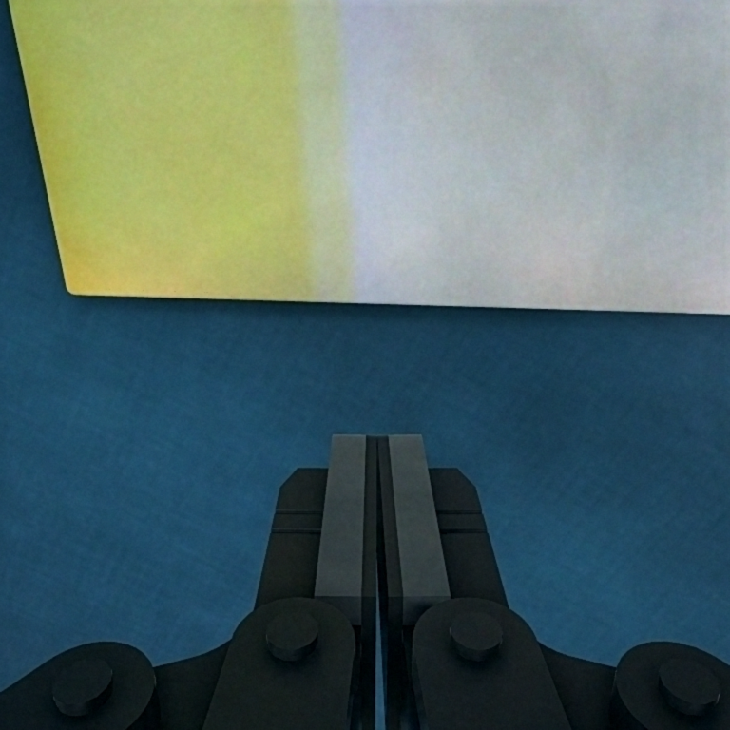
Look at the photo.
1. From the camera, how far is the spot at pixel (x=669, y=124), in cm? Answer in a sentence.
Seen from the camera, the spot at pixel (x=669, y=124) lies at a depth of 11.7cm.
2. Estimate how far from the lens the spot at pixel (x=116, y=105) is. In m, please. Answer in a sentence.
Relative to the camera, the spot at pixel (x=116, y=105) sits at a depth of 0.123m.
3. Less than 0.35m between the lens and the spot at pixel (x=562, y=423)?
yes
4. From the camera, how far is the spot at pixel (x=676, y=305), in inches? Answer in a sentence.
Relative to the camera, the spot at pixel (x=676, y=305) sits at a depth of 5.1in.
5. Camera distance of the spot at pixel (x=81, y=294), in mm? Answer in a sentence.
Seen from the camera, the spot at pixel (x=81, y=294) lies at a depth of 138mm.
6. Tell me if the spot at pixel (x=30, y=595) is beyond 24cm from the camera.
no
